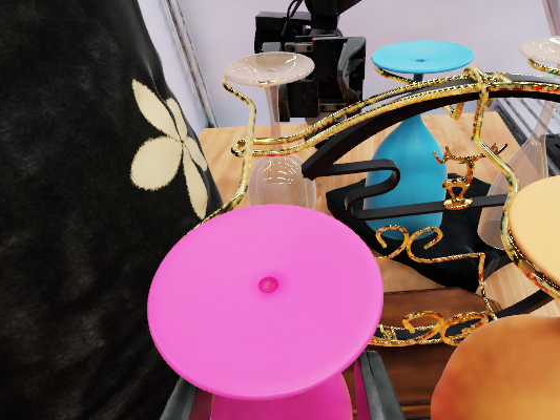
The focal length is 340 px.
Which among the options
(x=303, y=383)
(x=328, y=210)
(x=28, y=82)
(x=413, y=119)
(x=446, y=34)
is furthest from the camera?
(x=446, y=34)

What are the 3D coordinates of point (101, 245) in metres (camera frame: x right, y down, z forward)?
(-0.100, 0.020, 0.197)

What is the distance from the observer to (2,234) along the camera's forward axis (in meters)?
0.164

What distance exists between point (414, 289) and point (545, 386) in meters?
0.285

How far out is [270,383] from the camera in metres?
0.086

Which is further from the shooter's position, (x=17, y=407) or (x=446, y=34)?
(x=446, y=34)

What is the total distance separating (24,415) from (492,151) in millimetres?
291

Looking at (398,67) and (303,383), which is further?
(398,67)

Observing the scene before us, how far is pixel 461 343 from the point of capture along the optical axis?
7.42 inches

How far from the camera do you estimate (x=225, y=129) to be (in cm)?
87.3

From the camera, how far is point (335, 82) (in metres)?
0.425

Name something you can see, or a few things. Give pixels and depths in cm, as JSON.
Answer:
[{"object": "wine glass rack", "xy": [423, 337], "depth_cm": 25.5}, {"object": "pink wine glass", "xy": [272, 347], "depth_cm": 9.5}]

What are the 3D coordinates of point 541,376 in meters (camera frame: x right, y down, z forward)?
(0.112, 0.071, 0.138)

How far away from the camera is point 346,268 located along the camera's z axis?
0.375 feet

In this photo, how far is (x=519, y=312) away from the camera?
306 mm

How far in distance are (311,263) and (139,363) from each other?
0.179 meters

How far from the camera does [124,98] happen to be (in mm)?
208

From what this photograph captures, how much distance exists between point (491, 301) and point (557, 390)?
0.853 ft
